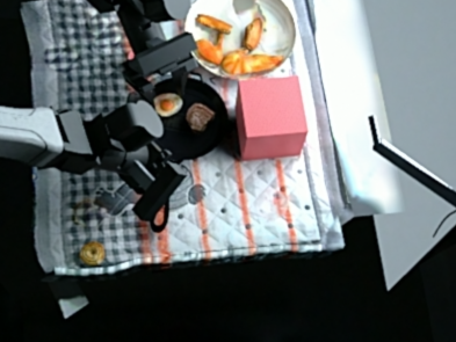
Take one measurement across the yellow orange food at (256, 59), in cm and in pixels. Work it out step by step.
Actual span ≈ 10.9 cm
Edge pixels: (221, 63), (284, 56)
Span in the image = sqrt((284 - 221)^2 + (63 - 56)^2) = 63 px
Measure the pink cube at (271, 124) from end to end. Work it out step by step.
Actual span ≈ 13.5 cm
Edge pixels: (267, 77), (275, 157)
Span in the image = sqrt((275 - 267)^2 + (157 - 77)^2) = 80 px
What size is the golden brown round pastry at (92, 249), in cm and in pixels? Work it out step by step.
Actual span ≈ 3.7 cm
Edge pixels: (92, 241), (92, 265)
Span in the image = 265 - 241 = 24 px
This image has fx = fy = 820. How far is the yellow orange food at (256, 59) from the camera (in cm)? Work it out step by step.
Depth = focal length * actual span / span in the image = 820 * 10.9 / 63 = 141.9 cm
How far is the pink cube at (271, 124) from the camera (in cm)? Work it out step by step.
Depth = focal length * actual span / span in the image = 820 * 13.5 / 80 = 138.4 cm
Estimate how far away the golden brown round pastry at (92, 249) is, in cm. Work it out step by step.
Depth = focal length * actual span / span in the image = 820 * 3.7 / 24 = 126.4 cm
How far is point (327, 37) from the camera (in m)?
1.475
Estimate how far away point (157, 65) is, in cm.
118.6
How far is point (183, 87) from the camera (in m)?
1.333
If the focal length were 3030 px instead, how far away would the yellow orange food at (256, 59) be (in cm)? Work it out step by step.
Depth = focal length * actual span / span in the image = 3030 * 10.9 / 63 = 524.2 cm
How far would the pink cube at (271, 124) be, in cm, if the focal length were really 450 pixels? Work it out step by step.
Depth = focal length * actual span / span in the image = 450 * 13.5 / 80 = 75.9 cm
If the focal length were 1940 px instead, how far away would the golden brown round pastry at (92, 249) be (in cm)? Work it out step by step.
Depth = focal length * actual span / span in the image = 1940 * 3.7 / 24 = 299.1 cm
